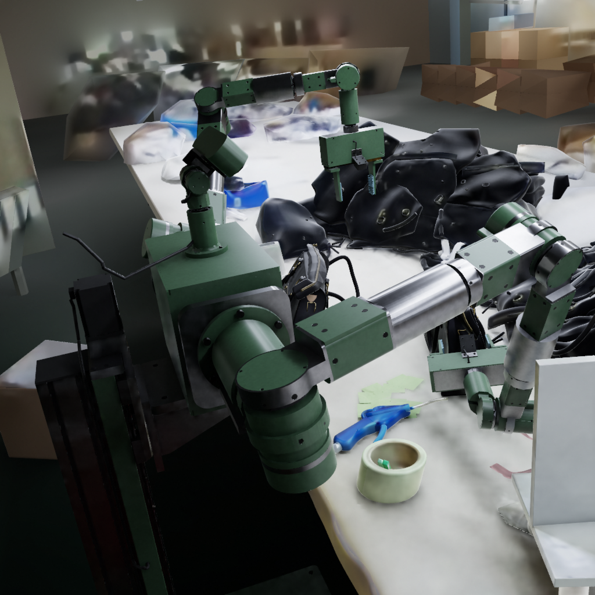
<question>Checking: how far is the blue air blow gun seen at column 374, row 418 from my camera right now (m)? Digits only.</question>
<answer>1.308</answer>
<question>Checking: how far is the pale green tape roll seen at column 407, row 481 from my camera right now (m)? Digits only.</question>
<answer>1.094</answer>
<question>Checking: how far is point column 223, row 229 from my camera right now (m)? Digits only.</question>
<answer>1.143</answer>
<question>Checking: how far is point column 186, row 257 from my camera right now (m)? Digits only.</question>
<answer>1.028</answer>
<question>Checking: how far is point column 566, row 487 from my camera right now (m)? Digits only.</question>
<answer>0.892</answer>
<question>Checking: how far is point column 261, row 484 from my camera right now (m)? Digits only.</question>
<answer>2.365</answer>
